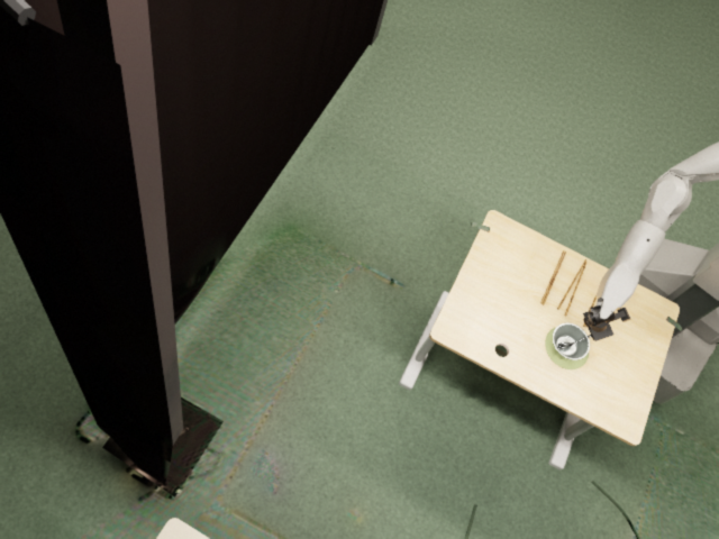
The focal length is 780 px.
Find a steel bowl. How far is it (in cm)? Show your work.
Pixel: (578, 354)
Opposite edges: (556, 326), (585, 355)
Size in the image = √((585 - 556)² + (355 - 326)²) = 41 px
True size ≈ 13.8 cm
Distance = focal length × true size / size in the image = 780 × 13.8 / 41 = 262.5 cm
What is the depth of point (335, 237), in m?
3.509
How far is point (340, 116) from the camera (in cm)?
381.8
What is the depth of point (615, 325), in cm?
280.9
